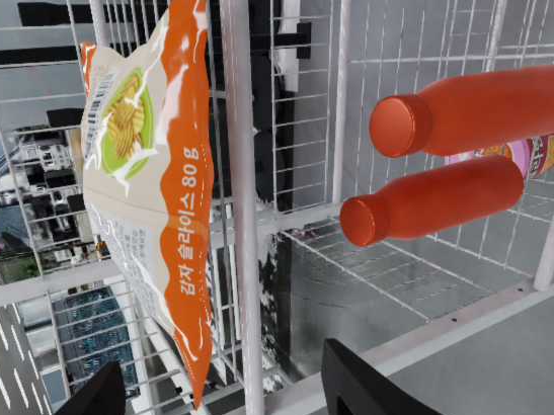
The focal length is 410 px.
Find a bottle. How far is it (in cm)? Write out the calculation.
Position in the image: (459, 101)
Edges: (482, 73), (492, 146)
Size in pixels = sqrt((492 - 482)^2 + (146 - 73)^2) = 74 px
Actual size: about 4.7 cm
Depth = focal length * actual size / size in pixels = 410 * 4.7 / 74 = 26.0 cm
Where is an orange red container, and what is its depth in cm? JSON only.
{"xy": [437, 195], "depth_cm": 29.0}
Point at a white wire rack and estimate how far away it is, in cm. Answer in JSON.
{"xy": [236, 32], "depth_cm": 14.6}
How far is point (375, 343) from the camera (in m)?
1.465
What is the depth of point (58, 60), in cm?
108.5
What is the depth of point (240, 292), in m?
0.193
